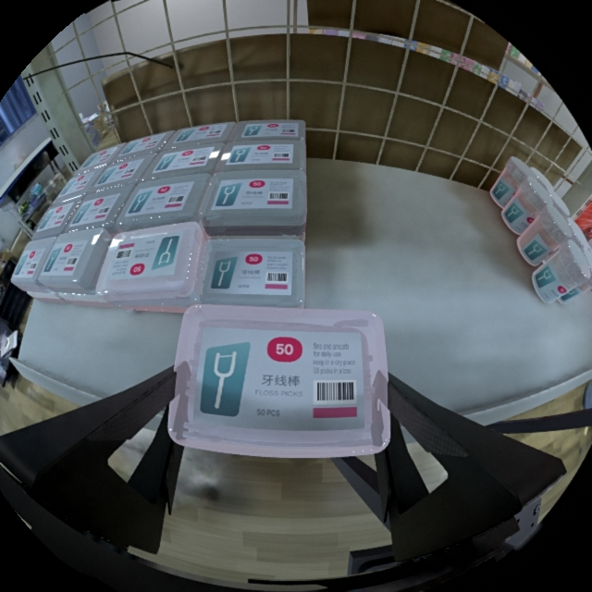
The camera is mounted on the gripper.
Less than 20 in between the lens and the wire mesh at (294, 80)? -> yes
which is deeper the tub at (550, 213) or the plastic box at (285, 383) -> the tub
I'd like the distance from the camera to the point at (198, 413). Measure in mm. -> 74 mm
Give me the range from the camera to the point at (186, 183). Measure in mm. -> 181 mm
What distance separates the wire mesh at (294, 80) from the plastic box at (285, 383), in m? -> 0.284 m
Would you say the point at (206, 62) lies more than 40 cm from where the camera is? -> no
